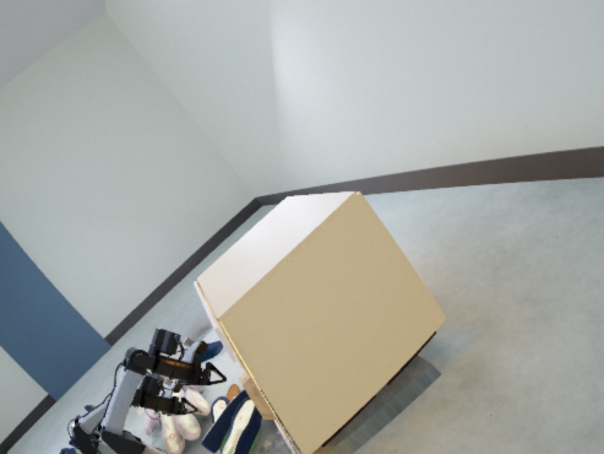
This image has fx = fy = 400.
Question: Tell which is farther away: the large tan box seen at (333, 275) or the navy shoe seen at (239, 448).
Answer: the navy shoe

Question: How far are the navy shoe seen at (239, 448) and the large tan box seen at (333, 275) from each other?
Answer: about 23.6 in

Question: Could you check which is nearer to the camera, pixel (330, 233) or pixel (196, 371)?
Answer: pixel (330, 233)

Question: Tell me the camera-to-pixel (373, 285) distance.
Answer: about 35.5 in

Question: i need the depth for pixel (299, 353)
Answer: about 33.4 in

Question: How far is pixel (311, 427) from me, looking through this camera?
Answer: about 34.3 in

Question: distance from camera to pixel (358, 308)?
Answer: about 35.1 in

